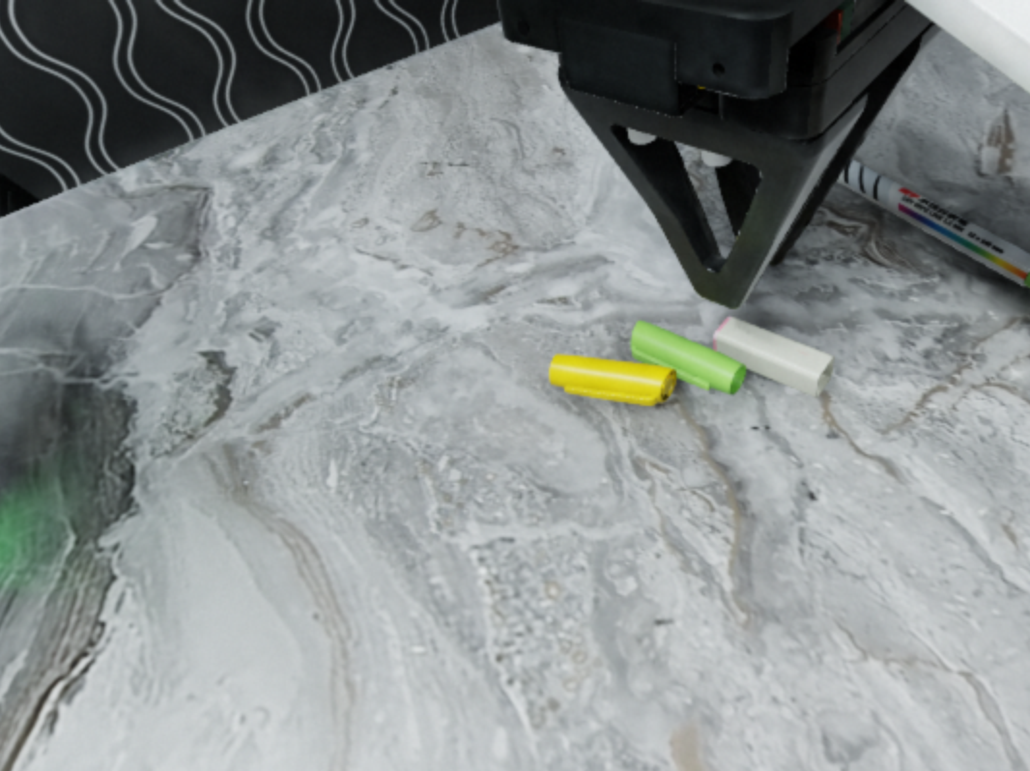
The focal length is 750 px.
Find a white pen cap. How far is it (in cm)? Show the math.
Location: (758, 348)
Opposite edges: (715, 333), (830, 379)
Size in pixels = √((830 − 715)² + (379 − 333)²) = 124 px
Real size ≈ 4.0 cm
Distance from the camera = focal length × real size ÷ size in pixels = 750 × 4.0 ÷ 124 = 24.2 cm
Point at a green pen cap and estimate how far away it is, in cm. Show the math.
Location: (696, 358)
Opposite edges: (632, 336), (741, 383)
Size in pixels = √((741 − 632)² + (383 − 336)²) = 119 px
Real size ≈ 4.0 cm
Distance from the camera = focal length × real size ÷ size in pixels = 750 × 4.0 ÷ 119 = 25.2 cm
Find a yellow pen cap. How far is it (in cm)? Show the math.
Location: (600, 385)
Opposite edges: (549, 372), (674, 388)
Size in pixels = √((674 − 549)² + (388 − 372)²) = 126 px
Real size ≈ 4.2 cm
Distance from the camera = focal length × real size ÷ size in pixels = 750 × 4.2 ÷ 126 = 25.0 cm
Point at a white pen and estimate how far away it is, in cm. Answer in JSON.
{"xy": [953, 225], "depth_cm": 27.0}
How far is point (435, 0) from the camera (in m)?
0.52
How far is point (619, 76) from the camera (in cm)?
14.1
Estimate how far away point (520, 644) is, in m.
0.20
